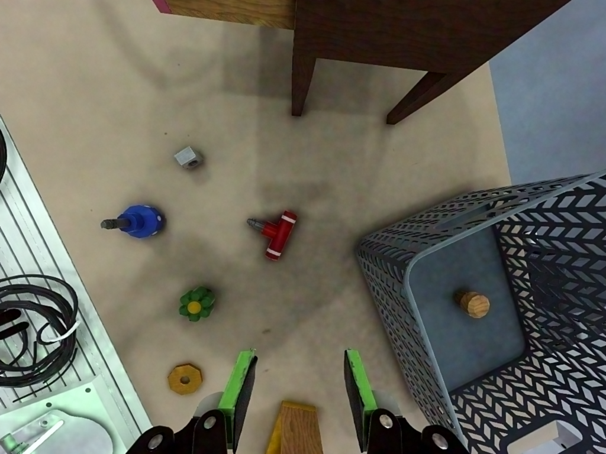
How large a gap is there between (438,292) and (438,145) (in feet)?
0.697

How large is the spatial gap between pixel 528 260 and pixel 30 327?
0.858 m

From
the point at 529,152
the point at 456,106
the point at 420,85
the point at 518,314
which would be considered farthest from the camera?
the point at 529,152

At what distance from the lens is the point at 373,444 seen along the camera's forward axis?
7.3cm

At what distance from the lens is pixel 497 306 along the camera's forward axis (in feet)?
0.981

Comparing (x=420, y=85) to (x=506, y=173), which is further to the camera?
(x=506, y=173)

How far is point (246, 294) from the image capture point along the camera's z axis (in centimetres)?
26.5

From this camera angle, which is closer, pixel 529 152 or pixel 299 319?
pixel 299 319

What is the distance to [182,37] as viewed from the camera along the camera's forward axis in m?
0.229

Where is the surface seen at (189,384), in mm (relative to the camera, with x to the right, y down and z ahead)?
(-155, 215, 264)

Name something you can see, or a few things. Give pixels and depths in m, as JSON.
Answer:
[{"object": "green knob", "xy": [193, 307], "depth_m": 0.225}, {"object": "octagonal wooden disc", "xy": [179, 385], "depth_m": 0.262}, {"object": "grey plastic basket", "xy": [466, 349], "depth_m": 0.300}, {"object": "red knob", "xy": [279, 233], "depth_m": 0.243}, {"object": "blue knob", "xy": [143, 223], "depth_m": 0.219}]

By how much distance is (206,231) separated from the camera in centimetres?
25.2

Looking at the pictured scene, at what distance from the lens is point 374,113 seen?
26.0cm

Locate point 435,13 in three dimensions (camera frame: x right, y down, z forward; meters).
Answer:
(0.078, -0.125, 0.113)

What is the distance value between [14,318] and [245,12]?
0.638 meters

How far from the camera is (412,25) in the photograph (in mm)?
121

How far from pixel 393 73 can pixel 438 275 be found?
28.9 cm

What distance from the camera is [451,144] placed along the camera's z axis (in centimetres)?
27.5
